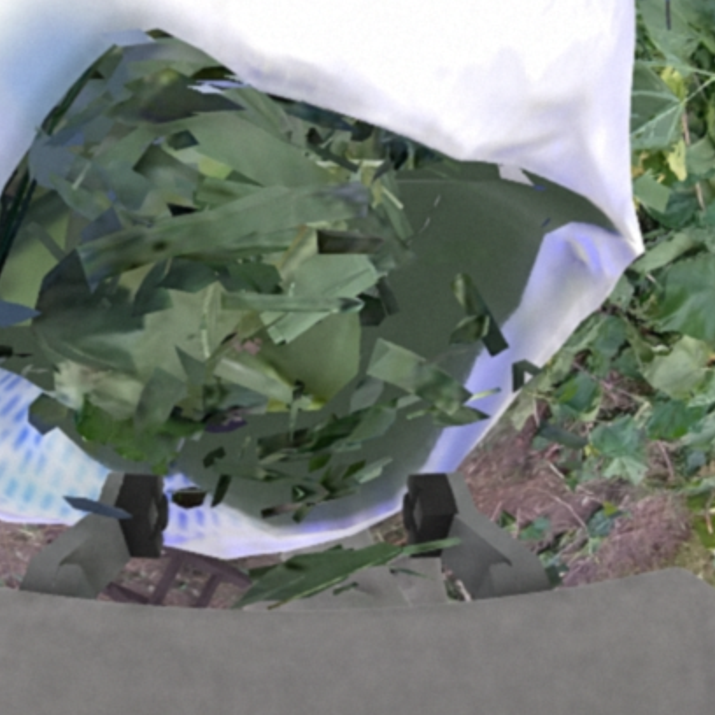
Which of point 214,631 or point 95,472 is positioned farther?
point 95,472

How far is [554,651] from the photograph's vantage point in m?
0.08

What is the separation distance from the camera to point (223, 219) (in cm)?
11.7

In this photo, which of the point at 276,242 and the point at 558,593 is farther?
the point at 276,242

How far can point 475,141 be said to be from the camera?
182 mm

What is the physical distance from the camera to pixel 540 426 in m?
0.18

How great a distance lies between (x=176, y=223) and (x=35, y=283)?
0.13 meters

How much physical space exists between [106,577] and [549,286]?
22.5 centimetres

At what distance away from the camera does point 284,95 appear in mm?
116

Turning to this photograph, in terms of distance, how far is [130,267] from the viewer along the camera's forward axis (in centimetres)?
10.9

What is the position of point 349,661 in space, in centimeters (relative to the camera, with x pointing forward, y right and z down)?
(7.6, 0.0, 5.1)

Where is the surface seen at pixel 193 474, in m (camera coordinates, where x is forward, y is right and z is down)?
(0.253, -0.085, 0.061)

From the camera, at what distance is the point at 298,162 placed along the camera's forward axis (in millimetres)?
138

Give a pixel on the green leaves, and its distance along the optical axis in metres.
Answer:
(121, 169), 0.134 metres

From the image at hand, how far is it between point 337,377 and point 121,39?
0.609 ft

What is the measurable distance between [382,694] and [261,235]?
118 mm

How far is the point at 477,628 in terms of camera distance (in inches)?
3.28

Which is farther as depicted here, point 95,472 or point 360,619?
point 95,472
